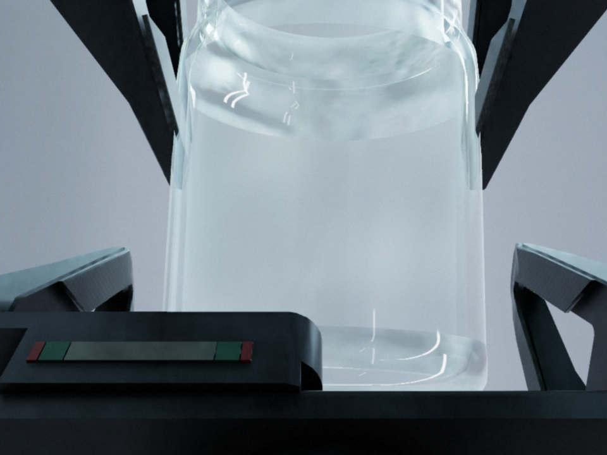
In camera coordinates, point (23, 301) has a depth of 0.149 meters.
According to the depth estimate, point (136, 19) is 0.181 meters from the camera.
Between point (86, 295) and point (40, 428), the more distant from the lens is point (86, 295).
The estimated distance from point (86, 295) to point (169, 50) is 0.076 meters.
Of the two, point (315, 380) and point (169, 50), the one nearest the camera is point (315, 380).
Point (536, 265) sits 0.193 meters from the camera.
